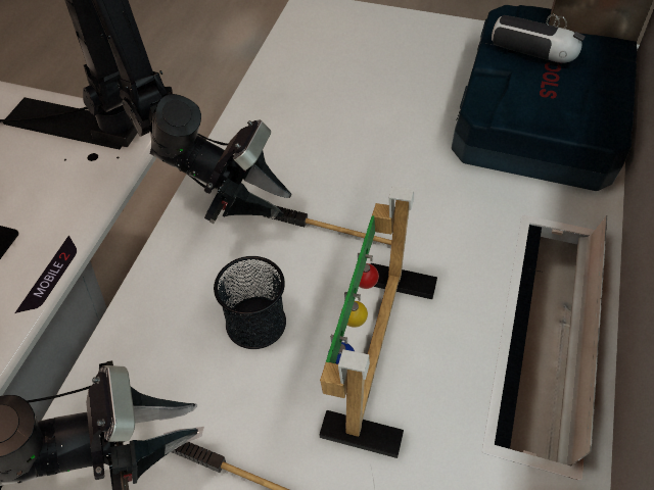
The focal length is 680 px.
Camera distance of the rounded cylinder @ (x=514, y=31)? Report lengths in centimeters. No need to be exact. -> 113 cm
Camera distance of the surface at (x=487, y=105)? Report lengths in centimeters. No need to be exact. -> 109 cm
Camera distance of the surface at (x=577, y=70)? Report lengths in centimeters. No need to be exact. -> 113 cm
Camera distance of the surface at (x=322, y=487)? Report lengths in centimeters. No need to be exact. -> 81 cm
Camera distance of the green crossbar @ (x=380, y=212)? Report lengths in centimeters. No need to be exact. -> 87 cm
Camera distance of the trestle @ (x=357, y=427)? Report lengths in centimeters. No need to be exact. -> 81 cm
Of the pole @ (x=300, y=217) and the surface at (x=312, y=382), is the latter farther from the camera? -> no
